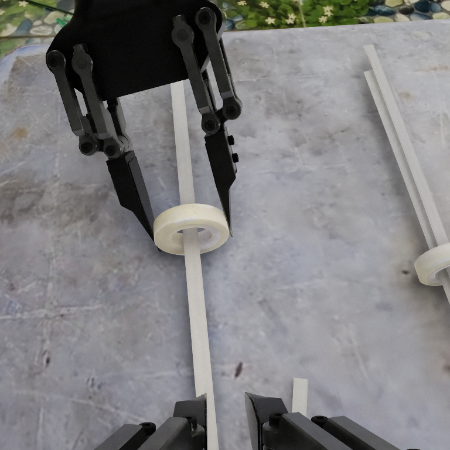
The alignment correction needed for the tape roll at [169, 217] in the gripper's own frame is twenty-nine millimetres to the left and eighty-four millimetres up.
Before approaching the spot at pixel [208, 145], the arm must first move eight millimetres to the left and one hundred twenty-two millimetres up.
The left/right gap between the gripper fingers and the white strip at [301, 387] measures forty-two millimetres to the right.
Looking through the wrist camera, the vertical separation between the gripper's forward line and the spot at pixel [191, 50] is one hundred sixty-three millimetres up.
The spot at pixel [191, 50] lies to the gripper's left.
